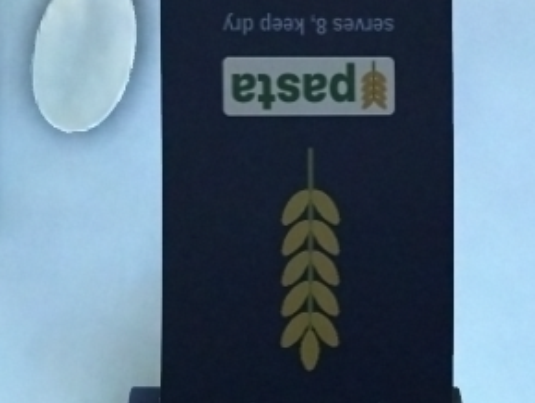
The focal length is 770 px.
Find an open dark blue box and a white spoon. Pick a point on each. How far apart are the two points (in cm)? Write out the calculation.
Open dark blue box: pixel (356, 302), depth: about 11.2 cm
White spoon: pixel (100, 28), depth: about 27.1 cm
Gap across the image: about 11.1 cm
Depth gap = 27.1 - 11.2 = 15.9 cm
Distance = sqrt(gap across the image^2 + depth gap^2) = sqrt(11.1^2 + 15.9^2) = 19.4 cm
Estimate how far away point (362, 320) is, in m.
0.112
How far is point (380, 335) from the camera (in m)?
0.112
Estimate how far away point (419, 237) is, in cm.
11.3
